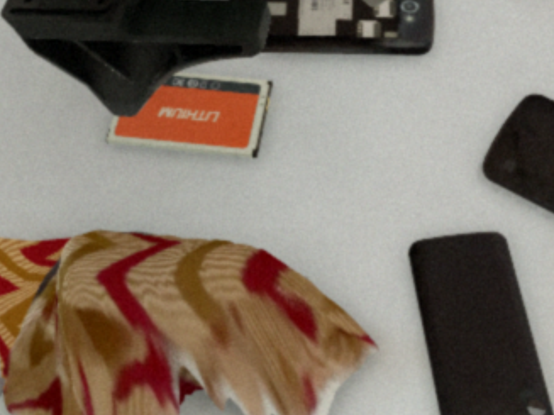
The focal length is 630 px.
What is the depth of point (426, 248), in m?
0.334
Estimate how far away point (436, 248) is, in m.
0.334
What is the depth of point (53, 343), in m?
0.300
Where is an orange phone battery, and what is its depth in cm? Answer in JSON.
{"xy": [199, 100], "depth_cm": 37.5}
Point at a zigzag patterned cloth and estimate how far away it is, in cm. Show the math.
Pixel: (121, 300)
Edges: (5, 384), (319, 290)
Apparent size = sqrt((319 - 5)^2 + (384 - 290)^2) = 328 px
Actual size ≈ 15.5 cm
Depth = focal length * actual size / apparent size = 630 * 15.5 / 328 = 29.8 cm
